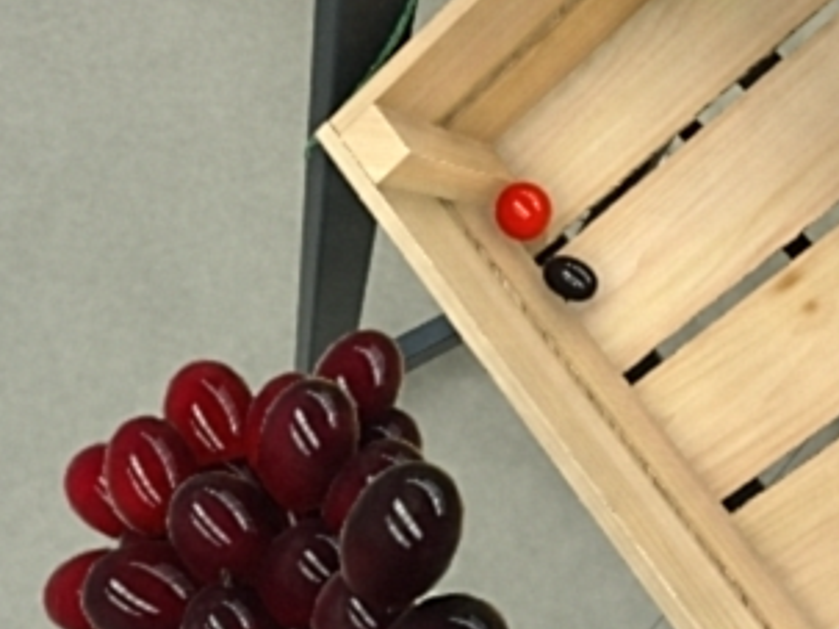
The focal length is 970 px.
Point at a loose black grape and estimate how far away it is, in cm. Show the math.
Pixel: (557, 278)
Edges: (542, 278), (597, 278)
Size in pixels = 597 - 542 = 55 px
Physical size ≈ 2.6 cm
Distance = focal length · physical size / size in pixels = 970 · 2.6 / 55 = 45.9 cm
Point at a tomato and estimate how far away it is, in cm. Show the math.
Pixel: (516, 203)
Edges: (502, 191), (543, 232)
Size in pixels = √((543 - 502)² + (232 - 191)²) = 58 px
Physical size ≈ 2.9 cm
Distance = focal length · physical size / size in pixels = 970 · 2.9 / 58 = 48.5 cm
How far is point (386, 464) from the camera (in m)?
0.187
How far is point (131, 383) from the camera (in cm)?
74.6
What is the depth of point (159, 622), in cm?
18.7
